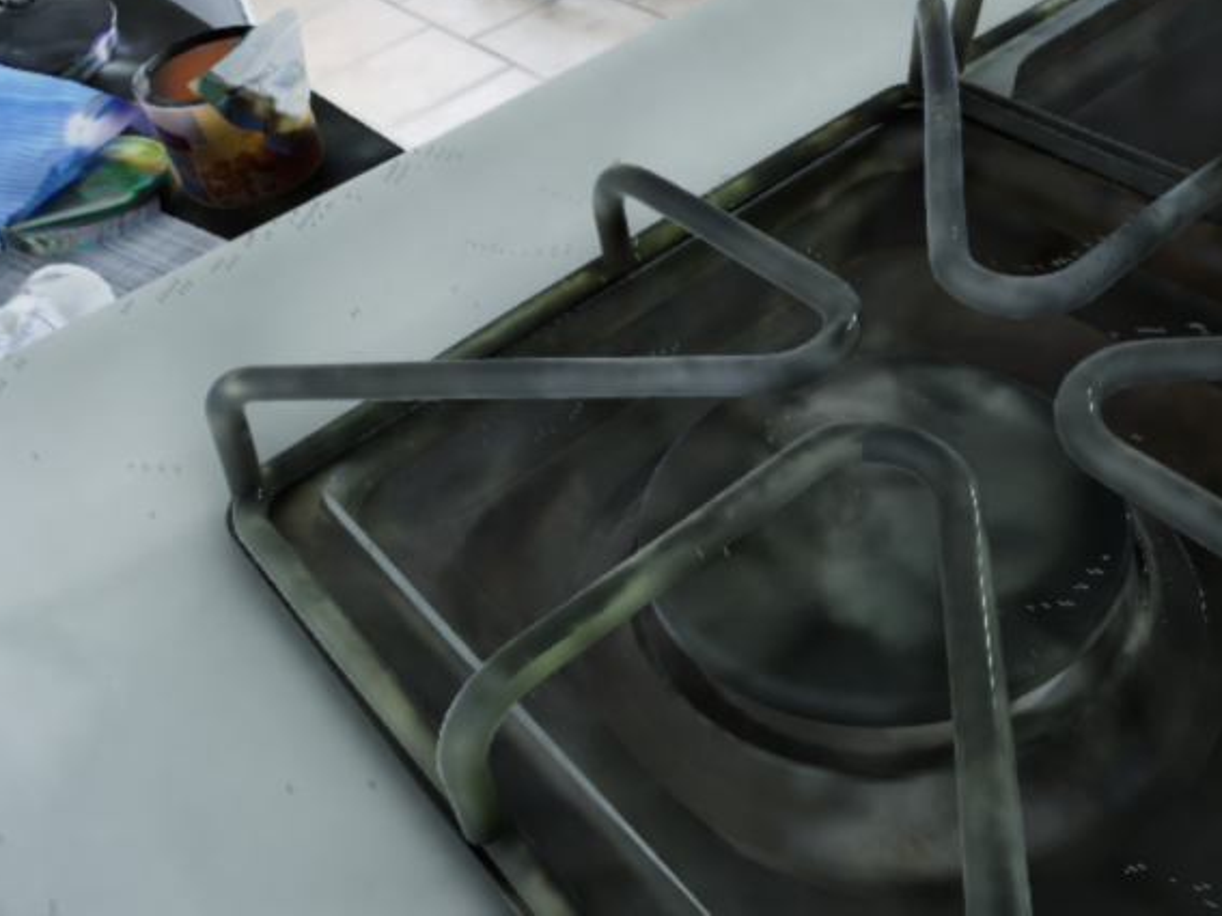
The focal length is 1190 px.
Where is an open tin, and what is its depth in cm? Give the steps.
Position in the image: (210, 149)
Edges: (159, 138), (310, 95)
Size in pixels = √((310 − 159)² + (138 − 95)²) = 157 px
True size ≈ 8.3 cm
Distance = focal length × true size / size in pixels = 1190 × 8.3 / 157 = 62.9 cm
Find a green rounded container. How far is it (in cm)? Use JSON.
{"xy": [80, 223], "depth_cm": 65.0}
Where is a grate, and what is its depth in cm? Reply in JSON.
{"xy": [975, 753], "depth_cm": 14.7}
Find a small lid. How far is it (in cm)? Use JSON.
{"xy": [63, 46], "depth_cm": 79.8}
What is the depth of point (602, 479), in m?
0.272
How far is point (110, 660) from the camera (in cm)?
22.6
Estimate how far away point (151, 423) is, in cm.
27.4
